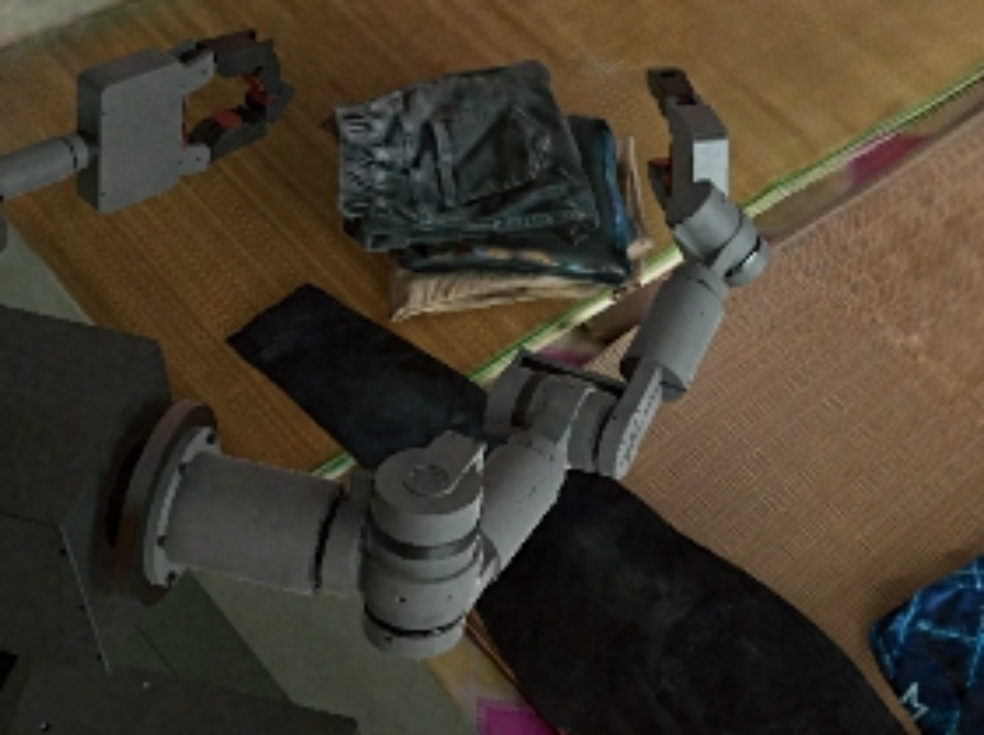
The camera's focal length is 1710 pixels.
[request] Quick check: width of the folded jeans at <495, 169>?
[reply] 0.32 m
[request] From the camera, how far is the dark folded garment at <607, 260>?
[reply] 2.21 m
[request] Please give distance of the dark folded garment at <607, 260> from the folded jeans at <495, 169>.
[reply] 0.19 m
[request] Can you tell how far the folded jeans at <495, 169> is from the camera?
[reply] 2.23 m
